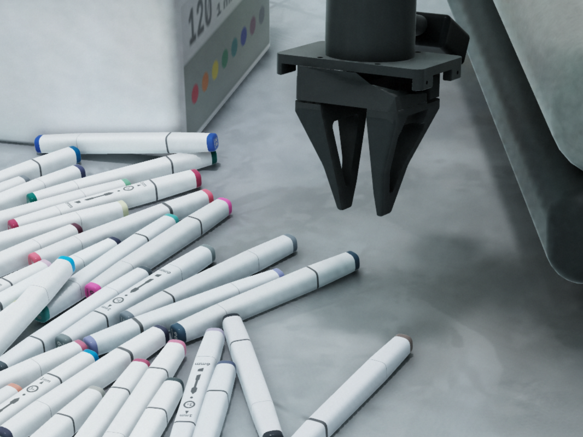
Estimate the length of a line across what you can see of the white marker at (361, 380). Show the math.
Real size ~ 1.7 cm
Endpoints: (354, 373), (373, 392)
Apparent size = sqrt((373 - 354)**2 + (392 - 373)**2) = 27 px
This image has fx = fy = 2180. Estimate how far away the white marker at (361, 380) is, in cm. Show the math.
Depth = focal length * real size / apparent size = 2180 * 1.7 / 27 = 137.3 cm
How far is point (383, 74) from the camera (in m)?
1.332
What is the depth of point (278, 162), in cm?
168.8
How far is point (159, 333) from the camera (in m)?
1.443
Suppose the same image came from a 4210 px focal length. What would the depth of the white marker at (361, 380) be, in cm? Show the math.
Depth = focal length * real size / apparent size = 4210 * 1.7 / 27 = 265.1 cm
